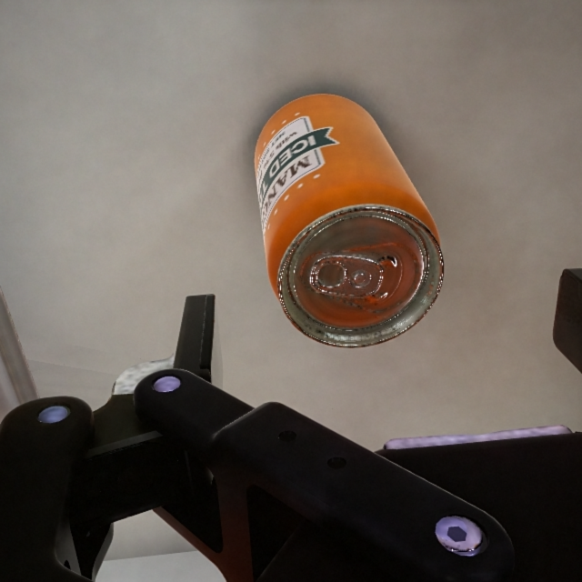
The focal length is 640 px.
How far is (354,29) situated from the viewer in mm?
255

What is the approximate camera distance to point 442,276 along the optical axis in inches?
7.79

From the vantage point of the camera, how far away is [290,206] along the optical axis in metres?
0.196

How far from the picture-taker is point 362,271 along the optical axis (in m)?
0.198

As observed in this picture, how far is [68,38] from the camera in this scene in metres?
0.247

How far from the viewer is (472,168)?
0.295 m

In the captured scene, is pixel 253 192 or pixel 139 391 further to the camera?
pixel 253 192

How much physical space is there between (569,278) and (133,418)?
107 millimetres

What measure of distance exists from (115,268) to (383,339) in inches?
5.99

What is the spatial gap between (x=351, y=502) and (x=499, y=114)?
0.244m

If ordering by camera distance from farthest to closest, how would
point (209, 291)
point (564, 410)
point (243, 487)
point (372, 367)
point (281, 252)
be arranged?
1. point (564, 410)
2. point (372, 367)
3. point (209, 291)
4. point (281, 252)
5. point (243, 487)

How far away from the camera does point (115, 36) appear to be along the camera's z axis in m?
0.248

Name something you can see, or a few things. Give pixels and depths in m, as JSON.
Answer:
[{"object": "orange drink can", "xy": [327, 165], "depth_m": 0.203}]

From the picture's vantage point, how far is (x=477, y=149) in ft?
0.950

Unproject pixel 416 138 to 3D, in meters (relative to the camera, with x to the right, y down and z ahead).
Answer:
(0.056, -0.068, 0.284)

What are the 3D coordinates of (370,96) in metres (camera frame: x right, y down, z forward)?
(0.034, -0.083, 0.271)

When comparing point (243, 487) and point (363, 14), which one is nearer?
point (243, 487)

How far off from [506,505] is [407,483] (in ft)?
0.052
